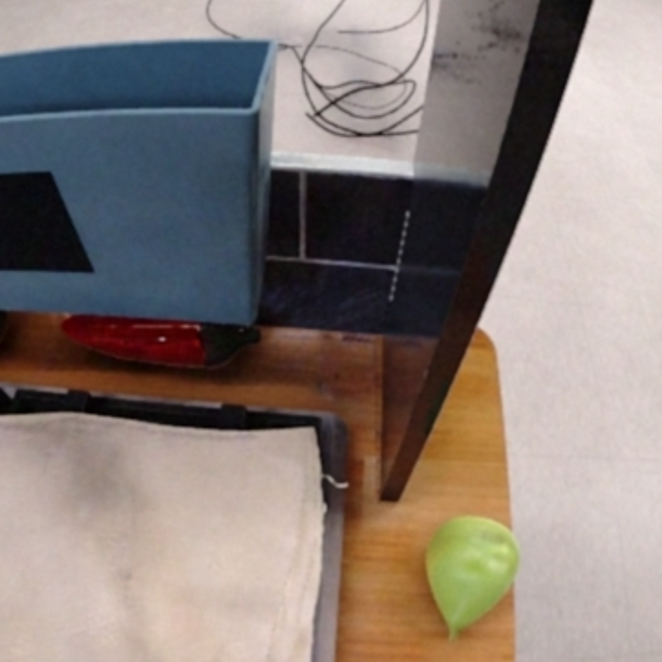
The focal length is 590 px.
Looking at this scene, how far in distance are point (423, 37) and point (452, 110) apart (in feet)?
5.532

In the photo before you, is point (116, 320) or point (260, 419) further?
point (116, 320)

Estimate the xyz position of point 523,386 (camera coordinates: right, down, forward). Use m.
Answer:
(0.309, 0.086, 0.904)

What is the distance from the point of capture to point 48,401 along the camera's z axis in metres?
0.230

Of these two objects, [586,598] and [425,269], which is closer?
[425,269]

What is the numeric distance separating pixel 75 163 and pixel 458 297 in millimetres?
112

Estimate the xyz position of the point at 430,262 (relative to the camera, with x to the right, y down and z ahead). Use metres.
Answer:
(0.028, -0.019, 0.164)

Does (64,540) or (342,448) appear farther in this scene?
(342,448)

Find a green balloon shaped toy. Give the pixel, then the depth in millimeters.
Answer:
[480,556], 191 millimeters

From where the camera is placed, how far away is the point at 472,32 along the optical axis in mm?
118

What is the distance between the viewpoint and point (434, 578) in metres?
0.200

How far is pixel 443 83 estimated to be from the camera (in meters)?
0.154

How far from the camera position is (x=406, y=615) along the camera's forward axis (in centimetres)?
21.0

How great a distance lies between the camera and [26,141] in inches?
5.73

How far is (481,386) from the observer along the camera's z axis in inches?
10.81

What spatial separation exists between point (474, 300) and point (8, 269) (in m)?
0.168

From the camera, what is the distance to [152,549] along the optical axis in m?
0.184

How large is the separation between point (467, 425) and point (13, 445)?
7.62 inches
